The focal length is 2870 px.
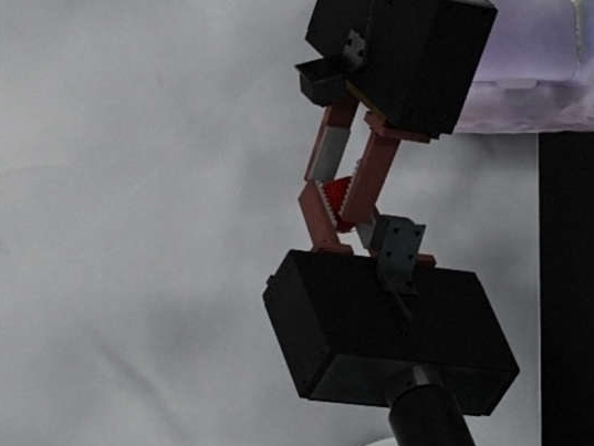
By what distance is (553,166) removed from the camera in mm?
2477

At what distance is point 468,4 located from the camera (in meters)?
1.767

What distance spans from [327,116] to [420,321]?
6.69 inches

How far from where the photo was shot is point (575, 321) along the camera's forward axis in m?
2.450

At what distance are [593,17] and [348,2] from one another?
0.225 metres

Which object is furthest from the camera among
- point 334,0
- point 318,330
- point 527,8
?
point 527,8

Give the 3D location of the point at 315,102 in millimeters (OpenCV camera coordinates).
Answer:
(12, -77, 1824)

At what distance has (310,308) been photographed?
1.755m

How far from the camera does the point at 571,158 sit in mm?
2478

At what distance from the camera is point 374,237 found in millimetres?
1811

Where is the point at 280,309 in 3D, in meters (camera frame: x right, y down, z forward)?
(-0.010, 0.054, 1.787)

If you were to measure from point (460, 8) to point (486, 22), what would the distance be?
2.2 cm

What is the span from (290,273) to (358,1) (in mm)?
189

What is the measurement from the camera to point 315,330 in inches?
68.74

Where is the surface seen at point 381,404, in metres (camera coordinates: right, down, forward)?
(0.052, 0.112, 1.780)

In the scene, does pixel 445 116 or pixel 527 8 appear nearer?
pixel 445 116

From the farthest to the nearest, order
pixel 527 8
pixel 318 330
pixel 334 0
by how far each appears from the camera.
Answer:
1. pixel 527 8
2. pixel 334 0
3. pixel 318 330

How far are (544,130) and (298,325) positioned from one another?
1.098ft

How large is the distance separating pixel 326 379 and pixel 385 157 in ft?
0.553

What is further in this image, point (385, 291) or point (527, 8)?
point (527, 8)

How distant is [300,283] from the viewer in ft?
5.803

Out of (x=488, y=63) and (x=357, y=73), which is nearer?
(x=357, y=73)

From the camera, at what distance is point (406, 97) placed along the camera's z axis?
5.838 ft
